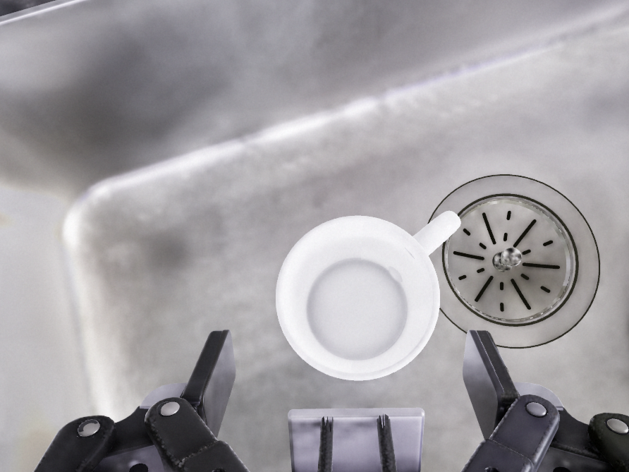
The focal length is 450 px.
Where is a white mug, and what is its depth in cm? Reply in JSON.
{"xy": [340, 295], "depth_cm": 27.0}
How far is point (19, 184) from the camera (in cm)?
23.1
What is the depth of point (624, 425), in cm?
11.4
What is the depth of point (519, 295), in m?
0.286
